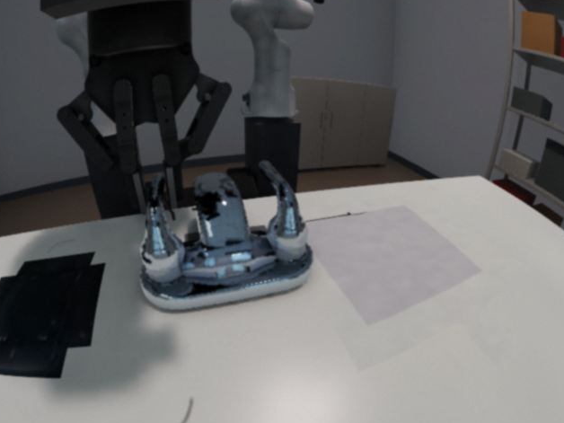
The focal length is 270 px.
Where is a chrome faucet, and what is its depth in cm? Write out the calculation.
Location: (164, 270)
Opposite edges: (141, 244), (307, 226)
Size in the image = √((307 - 141)² + (244 - 226)²) = 167 px
Real size ≈ 12.0 cm
Distance = focal length × real size / size in the image = 270 × 12.0 / 167 = 19.4 cm
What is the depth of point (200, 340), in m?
0.158
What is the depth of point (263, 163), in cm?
23.7
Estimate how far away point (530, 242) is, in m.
0.239
